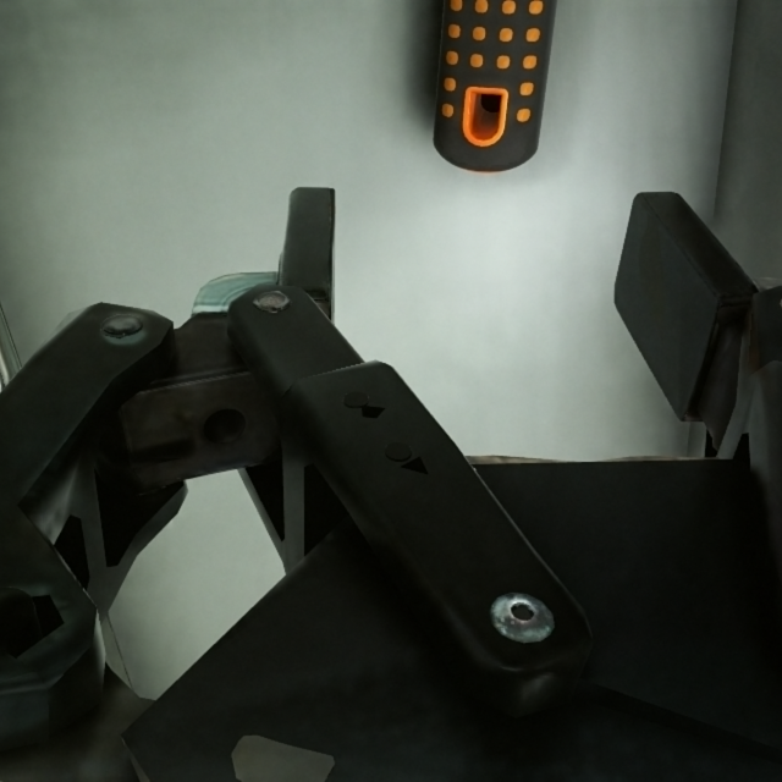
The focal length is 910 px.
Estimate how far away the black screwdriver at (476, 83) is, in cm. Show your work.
True size ≈ 2.7 cm
Edge pixels: (437, 80), (545, 89)
Apparent size = sqrt((545 - 437)^2 + (89 - 80)^2) = 108 px
Distance from the camera = focal length * true size / apparent size = 910 * 2.7 / 108 = 22.8 cm
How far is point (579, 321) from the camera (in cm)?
29.5
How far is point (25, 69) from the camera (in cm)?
25.1
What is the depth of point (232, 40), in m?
0.25
